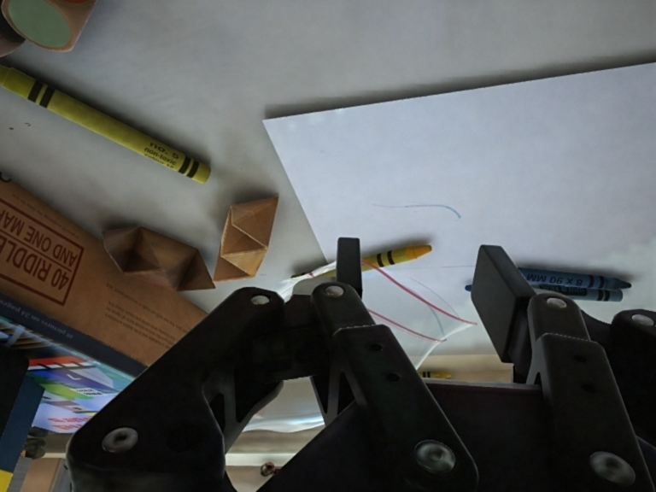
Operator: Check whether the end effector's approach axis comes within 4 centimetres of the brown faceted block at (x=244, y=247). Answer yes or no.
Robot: no
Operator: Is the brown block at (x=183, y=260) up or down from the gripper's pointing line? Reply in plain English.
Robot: For pointing at the brown block at (x=183, y=260), the required vertical shift in the gripper's frame is down.
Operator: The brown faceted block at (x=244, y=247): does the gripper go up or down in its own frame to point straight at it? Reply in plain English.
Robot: To aim directly at the brown faceted block at (x=244, y=247), the end effector must shift, in its own frame, down.
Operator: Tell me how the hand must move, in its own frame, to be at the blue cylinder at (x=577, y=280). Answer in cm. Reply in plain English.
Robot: The hand-frame displacement from the fingertips to the blue cylinder at (x=577, y=280) is 11.0 centimetres right, 5.7 centimetres down and 9.7 centimetres forward.
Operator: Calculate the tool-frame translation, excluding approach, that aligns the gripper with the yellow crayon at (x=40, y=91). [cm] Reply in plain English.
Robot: The alignment correction needed for the yellow crayon at (x=40, y=91) in the gripper's own frame is 13.8 centimetres left and 5.4 centimetres up.
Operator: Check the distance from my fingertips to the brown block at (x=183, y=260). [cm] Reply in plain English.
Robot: The separation between the fingertips and the brown block at (x=183, y=260) measures 15.4 centimetres.
